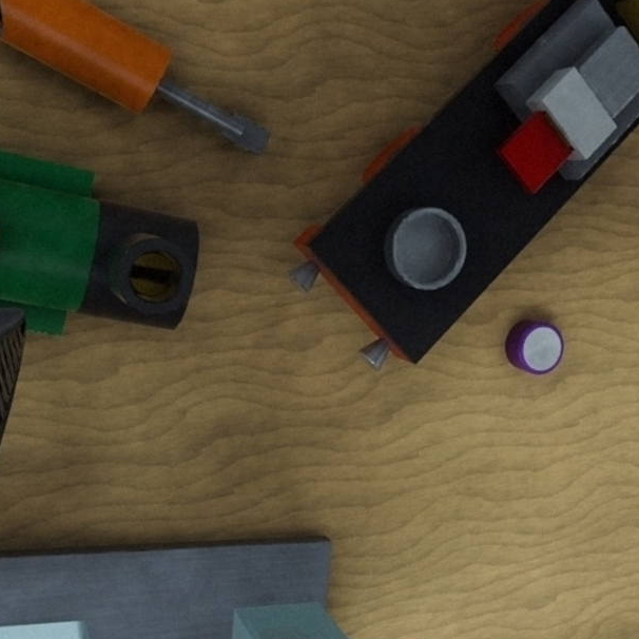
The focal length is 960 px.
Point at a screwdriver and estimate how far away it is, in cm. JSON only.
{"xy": [62, 41], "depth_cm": 25.0}
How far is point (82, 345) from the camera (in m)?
0.278
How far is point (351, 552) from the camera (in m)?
0.317
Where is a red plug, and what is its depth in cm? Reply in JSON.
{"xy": [528, 162], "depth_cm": 26.8}
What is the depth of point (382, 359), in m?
0.279
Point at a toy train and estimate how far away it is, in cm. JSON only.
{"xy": [447, 247], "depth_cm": 27.6}
